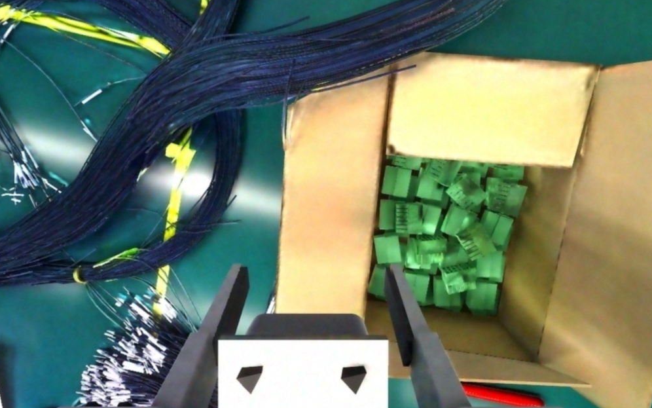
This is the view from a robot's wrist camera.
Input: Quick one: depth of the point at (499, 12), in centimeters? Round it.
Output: 28 centimeters
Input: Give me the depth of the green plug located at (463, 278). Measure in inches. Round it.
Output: 11 inches
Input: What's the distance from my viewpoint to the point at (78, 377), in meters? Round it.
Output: 0.38 meters
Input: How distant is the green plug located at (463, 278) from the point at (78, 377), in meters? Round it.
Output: 0.43 meters
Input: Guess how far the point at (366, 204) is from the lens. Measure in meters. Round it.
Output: 0.25 meters
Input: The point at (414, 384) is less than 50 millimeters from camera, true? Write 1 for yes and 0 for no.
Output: 0
